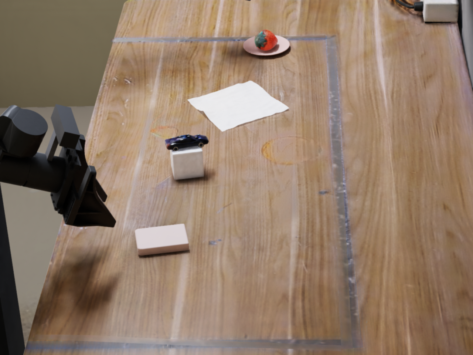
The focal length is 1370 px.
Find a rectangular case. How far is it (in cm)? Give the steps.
Pixel: (155, 242)
Endpoints: (136, 242), (187, 236)
Span in pixels = √((187 − 136)² + (242 − 236)²) = 51 px
Physical span ≈ 8.4 cm
Distance from the camera = focal length × physical span / span in pixels = 1370 × 8.4 / 51 = 225.6 cm
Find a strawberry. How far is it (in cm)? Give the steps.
Pixel: (265, 39)
Endpoints: (257, 32), (272, 48)
Span in pixels = √((272 − 257)² + (48 − 32)²) = 22 px
Physical span ≈ 4.4 cm
Distance from the camera = focal length × physical span / span in pixels = 1370 × 4.4 / 22 = 274.0 cm
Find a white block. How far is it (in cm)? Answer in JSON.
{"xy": [180, 164], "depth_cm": 240.5}
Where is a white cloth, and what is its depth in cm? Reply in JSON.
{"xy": [218, 108], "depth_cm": 263.7}
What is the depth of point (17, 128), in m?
2.04
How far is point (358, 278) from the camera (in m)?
2.15
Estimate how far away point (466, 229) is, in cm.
225.0
